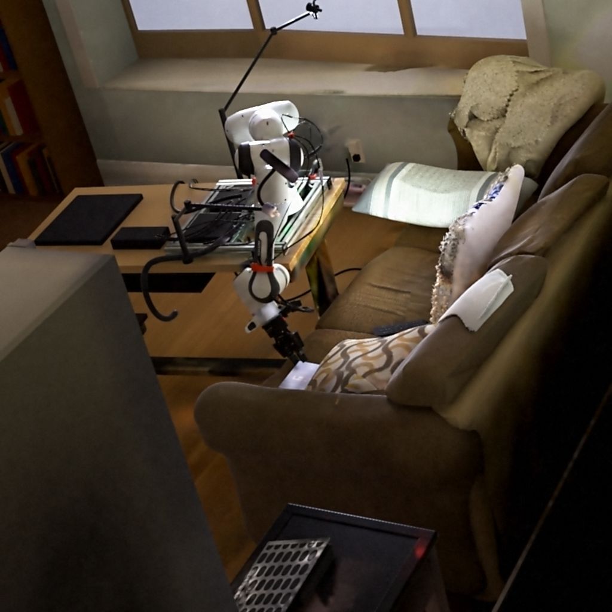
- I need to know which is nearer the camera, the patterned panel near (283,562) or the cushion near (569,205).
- The patterned panel.
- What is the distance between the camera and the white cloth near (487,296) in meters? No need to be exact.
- 3.8 m.
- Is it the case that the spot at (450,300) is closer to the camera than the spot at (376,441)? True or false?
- False.
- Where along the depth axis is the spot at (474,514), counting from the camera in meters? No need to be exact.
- 3.8 m.
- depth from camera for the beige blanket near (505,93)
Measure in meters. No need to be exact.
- 5.2 m.
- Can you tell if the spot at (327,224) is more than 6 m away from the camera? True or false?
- False.
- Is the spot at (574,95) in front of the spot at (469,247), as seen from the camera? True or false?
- False.
